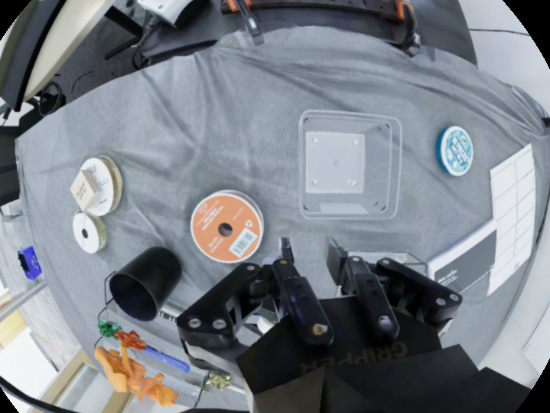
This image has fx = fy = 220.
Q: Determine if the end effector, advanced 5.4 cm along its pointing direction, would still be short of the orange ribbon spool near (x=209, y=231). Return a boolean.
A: True
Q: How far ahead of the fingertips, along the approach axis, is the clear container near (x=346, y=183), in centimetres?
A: The fingertips would come level with the clear container near (x=346, y=183) after a forward move of 10.6 cm.
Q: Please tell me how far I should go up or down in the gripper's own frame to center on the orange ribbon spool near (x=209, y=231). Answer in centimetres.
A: The up/down offset of the orange ribbon spool near (x=209, y=231) from the tool axis, in the gripper's own frame, is 3.3 cm down.
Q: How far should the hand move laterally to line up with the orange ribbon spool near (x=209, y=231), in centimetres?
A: In the left-right direction, the orange ribbon spool near (x=209, y=231) is displaced from the claw by 10.9 cm to the left.
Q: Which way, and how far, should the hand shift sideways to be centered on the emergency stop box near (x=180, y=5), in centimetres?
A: With respect to the gripper tips, the lateral displacement of the emergency stop box near (x=180, y=5) is 15.1 cm to the left.
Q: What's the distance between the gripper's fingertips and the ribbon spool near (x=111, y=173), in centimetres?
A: The Euclidean distance from the gripper fingertips to the ribbon spool near (x=111, y=173) is 31.8 cm.
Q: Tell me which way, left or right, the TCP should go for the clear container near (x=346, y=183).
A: To reach the clear container near (x=346, y=183), the hand has to go right.
